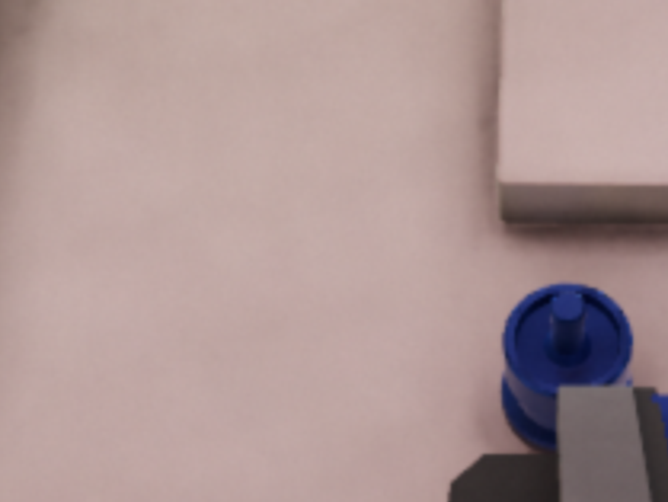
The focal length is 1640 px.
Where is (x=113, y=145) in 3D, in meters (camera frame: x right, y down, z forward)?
(-0.026, -0.013, 0.201)

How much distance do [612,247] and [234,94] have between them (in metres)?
0.050

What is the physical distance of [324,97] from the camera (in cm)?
20.1

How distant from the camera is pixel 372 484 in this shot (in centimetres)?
17.5

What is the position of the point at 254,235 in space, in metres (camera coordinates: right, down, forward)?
(-0.009, -0.002, 0.192)

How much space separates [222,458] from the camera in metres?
0.179

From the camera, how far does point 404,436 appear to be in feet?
0.583

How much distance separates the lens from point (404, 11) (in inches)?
8.10

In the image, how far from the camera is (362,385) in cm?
18.1

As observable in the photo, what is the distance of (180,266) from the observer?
19.1 cm

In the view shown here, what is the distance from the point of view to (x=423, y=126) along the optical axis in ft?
0.646

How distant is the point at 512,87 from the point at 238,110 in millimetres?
35

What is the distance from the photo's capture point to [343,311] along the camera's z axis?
18.6cm

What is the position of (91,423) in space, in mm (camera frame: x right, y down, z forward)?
(-26, 19, 183)
